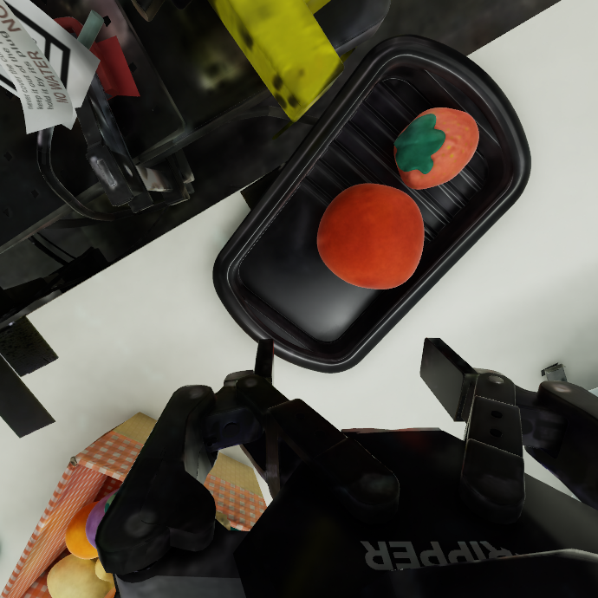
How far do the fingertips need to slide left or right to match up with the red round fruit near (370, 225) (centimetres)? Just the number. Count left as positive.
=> -2.7
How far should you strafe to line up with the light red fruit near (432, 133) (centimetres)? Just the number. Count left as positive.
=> -7.0
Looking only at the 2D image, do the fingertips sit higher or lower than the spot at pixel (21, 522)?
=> higher
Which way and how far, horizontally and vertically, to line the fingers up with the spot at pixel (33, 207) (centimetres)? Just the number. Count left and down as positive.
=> [20.7, -6.7]
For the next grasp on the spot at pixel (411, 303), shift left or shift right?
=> right
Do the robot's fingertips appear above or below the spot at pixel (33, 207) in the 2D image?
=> below
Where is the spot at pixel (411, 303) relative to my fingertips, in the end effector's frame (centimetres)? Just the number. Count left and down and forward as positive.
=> [-7.6, 1.0, 10.9]
